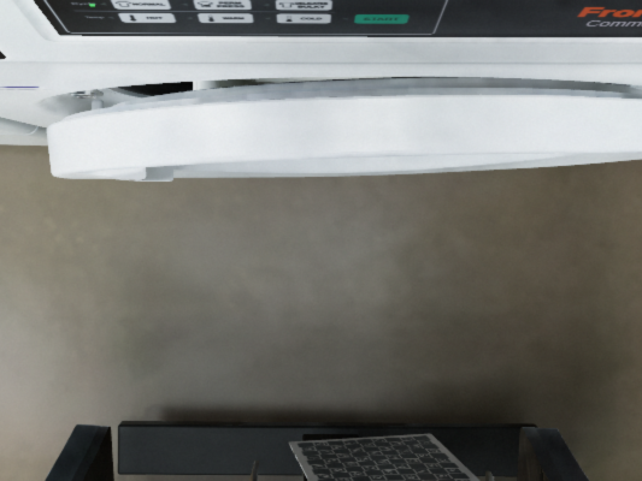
The surface at (x=349, y=477) from the surface at (x=560, y=327), distance? Use a full sentence. Answer: Going straight from the surface at (x=349, y=477) to the surface at (x=560, y=327) covers 0.49 metres.
Depth of the surface at (x=560, y=327) from the viewer? Use a full sentence. Answer: The surface at (x=560, y=327) has a depth from the camera of 1.38 metres.
Which of the surface at (x=472, y=273) and the surface at (x=349, y=477) is the camera farther from? Use a full sentence. Answer: As for the surface at (x=472, y=273) and the surface at (x=349, y=477), the farther away is the surface at (x=472, y=273).
What is the depth value of the surface at (x=593, y=384)? Use a full sentence. Answer: The photo places the surface at (x=593, y=384) at a depth of 1.39 metres.
The surface at (x=525, y=119) is how far from the camera? Use a full sentence. Answer: The surface at (x=525, y=119) is at a depth of 0.55 metres.
How much is the distance from the surface at (x=593, y=384) to the surface at (x=187, y=202)? Use a full sentence. Answer: Between the surface at (x=593, y=384) and the surface at (x=187, y=202), the distance is 0.67 metres.
